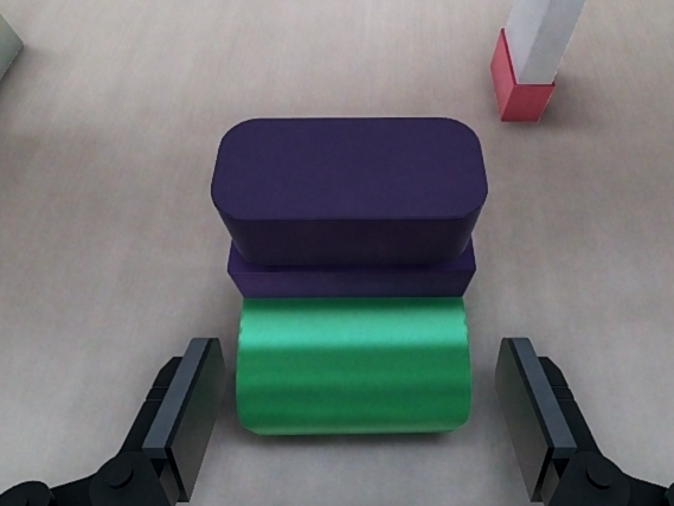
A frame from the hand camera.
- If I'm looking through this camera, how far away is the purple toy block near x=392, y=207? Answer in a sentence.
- The distance between the lens and the purple toy block near x=392, y=207 is 9.3 centimeters.
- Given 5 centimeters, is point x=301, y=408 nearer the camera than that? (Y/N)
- N
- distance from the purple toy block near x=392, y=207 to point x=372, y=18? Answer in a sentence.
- The Euclidean distance from the purple toy block near x=392, y=207 to point x=372, y=18 measures 19.0 centimeters.
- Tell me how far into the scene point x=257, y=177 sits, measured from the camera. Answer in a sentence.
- Relative to the camera, point x=257, y=177 sits at a depth of 9.8 centimeters.
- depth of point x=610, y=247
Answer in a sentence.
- As far as I can tell, point x=610, y=247 is 17.2 centimeters from the camera.
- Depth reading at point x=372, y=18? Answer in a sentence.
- The camera is separated from point x=372, y=18 by 24.0 centimeters.
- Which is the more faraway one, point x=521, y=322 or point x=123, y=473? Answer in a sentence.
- Comparing how far point x=521, y=322 and point x=123, y=473 are from the camera, the farther is point x=521, y=322.
